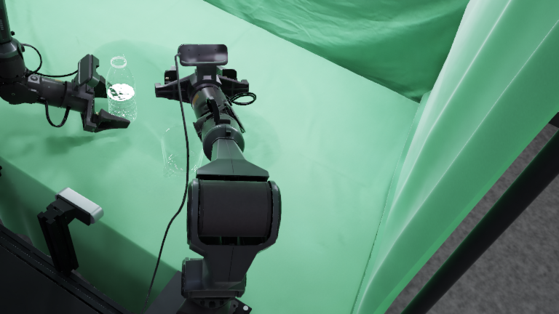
Operator: between the point at (318, 90) and the clear water bottle located at (121, 97) which is further from camera
Format: JSON
Robot: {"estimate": "point at (318, 90)"}
Operator: Tell me: the point at (531, 191) or the point at (223, 100), which is nearer the camera? Format: JSON
Robot: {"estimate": "point at (531, 191)"}
Operator: Let me know whether the point at (554, 272) is farther from the camera than 30 in. Format: JSON
Robot: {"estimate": true}
Operator: If you measured straight from the clear water bottle located at (121, 97) to the point at (531, 191) with a ruler, what would you get in inches? Format: JSON
Robot: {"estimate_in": 33.8}
Operator: By what amount is the point at (549, 209) deeper than the point at (218, 253) in inches? Format: JSON
Robot: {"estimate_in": 66.5}
Operator: How far is the point at (223, 100) located from the point at (554, 272) in inches? Format: JSON
Robot: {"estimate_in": 70.0}
Operator: Compute the depth of the point at (179, 123) in camera coordinates. I need it in inches. Format: JSON
Robot: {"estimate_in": 46.1}
